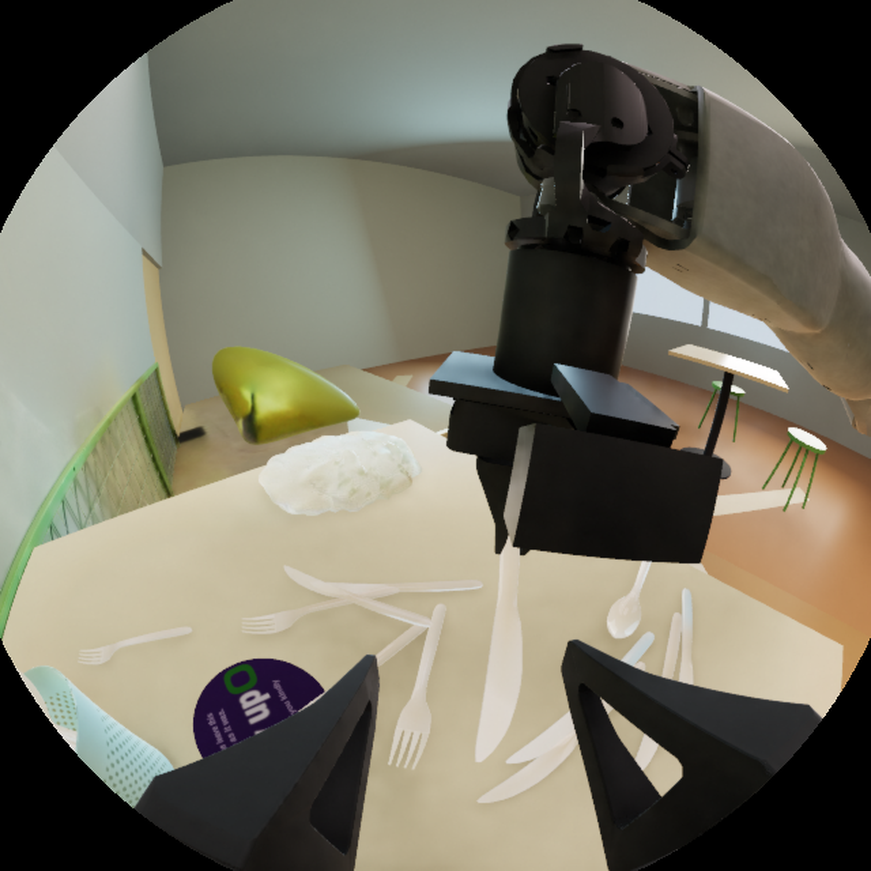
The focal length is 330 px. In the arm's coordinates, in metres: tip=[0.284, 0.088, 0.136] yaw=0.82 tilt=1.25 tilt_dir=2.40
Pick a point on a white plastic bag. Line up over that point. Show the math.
White plastic bag: at (374, 472)
Spot straight below the gripper: (457, 749)
Error right in the picture: about -0.090 m
Error up in the picture: about 0.306 m
Picture right, in the arm's axes = (cos(yaw), sin(yaw)) = (cos(0.82), sin(0.82)) = (0.682, 0.731)
Picture up, in the arm's axes = (-sin(yaw), cos(yaw)) = (-0.731, 0.682)
Move = error right * picture right + error up * picture up = -0.090 * (0.682, 0.731) + 0.306 * (-0.731, 0.682) = (-0.285, 0.143) m
New position = tip + move = (0.284, 0.088) + (-0.285, 0.143) = (-0.001, 0.231) m
Length of the move = sqrt((-0.285)^2 + 0.143^2) = 0.319 m
Already lined up (within 0.02 m)? 0.319 >= 0.02, so no
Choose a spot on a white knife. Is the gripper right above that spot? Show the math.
White knife: at (509, 679)
Spot straight below the gripper: (457, 749)
Error right in the picture: about 0.019 m
Error up in the picture: about 0.011 m
Picture right, in the arm's axes = (cos(yaw), sin(yaw)) = (cos(0.82), sin(0.82)) = (0.682, 0.731)
Picture up, in the arm's axes = (-sin(yaw), cos(yaw)) = (-0.731, 0.682)
Move = error right * picture right + error up * picture up = 0.019 * (0.682, 0.731) + 0.011 * (-0.731, 0.682) = (0.005, 0.021) m
New position = tip + move = (0.284, 0.088) + (0.005, 0.021) = (0.289, 0.109) m
Length of the move = sqrt(0.005^2 + 0.021^2) = 0.022 m
Lined up (within 0.02 m)? 0.022 >= 0.02, so no
